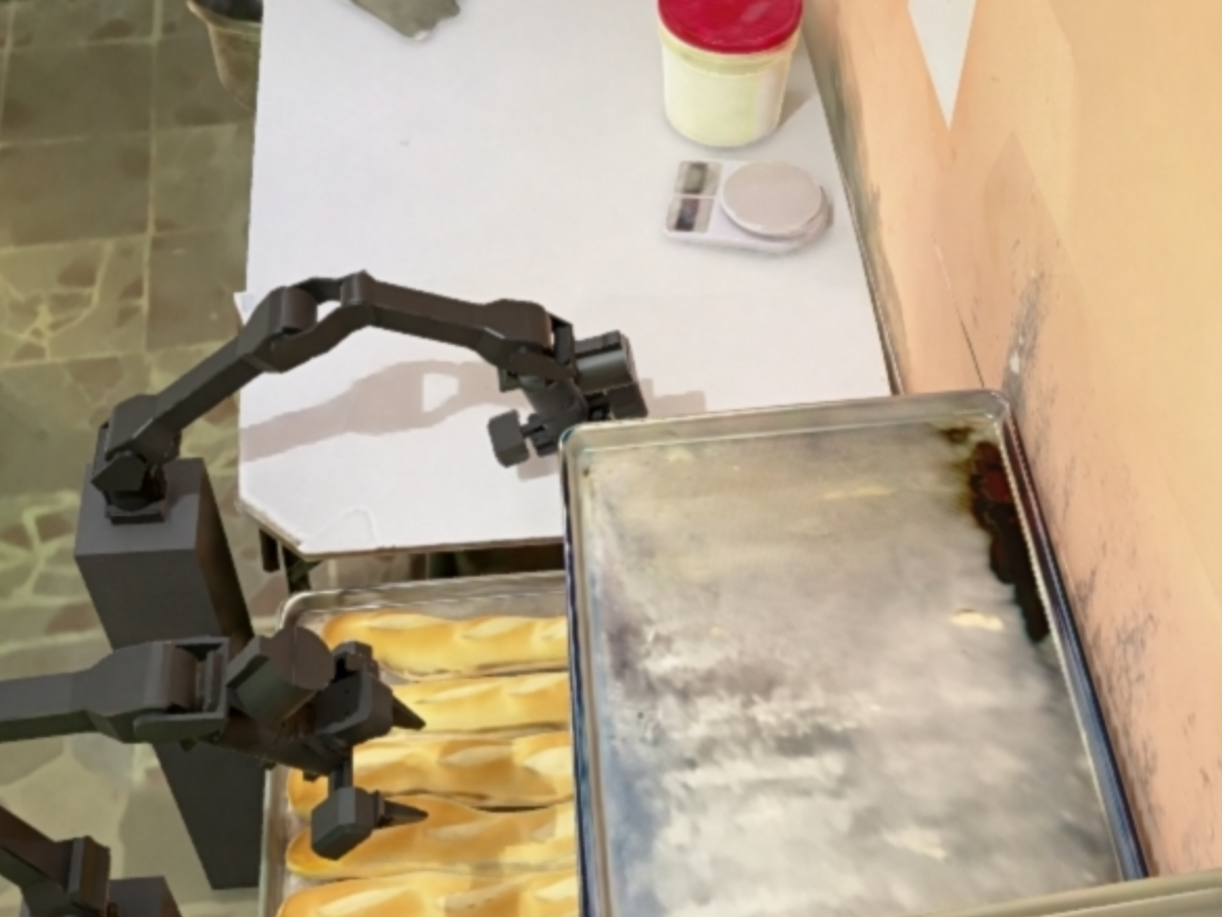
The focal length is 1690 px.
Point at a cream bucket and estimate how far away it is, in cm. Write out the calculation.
Location: (740, 109)
Edge pixels: (664, 81), (785, 88)
Size in pixels = sqrt((785 - 664)^2 + (88 - 81)^2) = 121 px
Actual size ≈ 17.3 cm
Depth = focal length * actual size / size in pixels = 1690 * 17.3 / 121 = 241.6 cm
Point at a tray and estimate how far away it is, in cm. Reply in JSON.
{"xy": [1133, 909], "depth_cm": 108.1}
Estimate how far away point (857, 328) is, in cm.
223.3
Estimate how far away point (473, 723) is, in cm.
180.4
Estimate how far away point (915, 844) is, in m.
1.438
